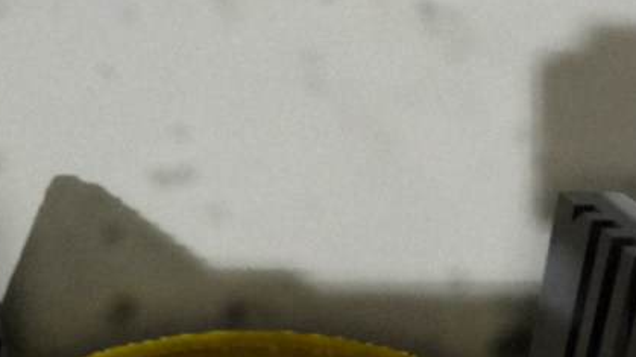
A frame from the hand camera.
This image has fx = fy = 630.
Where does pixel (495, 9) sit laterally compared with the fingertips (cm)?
Right by 3.1 cm
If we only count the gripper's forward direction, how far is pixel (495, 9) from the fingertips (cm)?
3.0 cm
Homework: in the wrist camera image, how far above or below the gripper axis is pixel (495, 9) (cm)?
Up by 2.8 cm
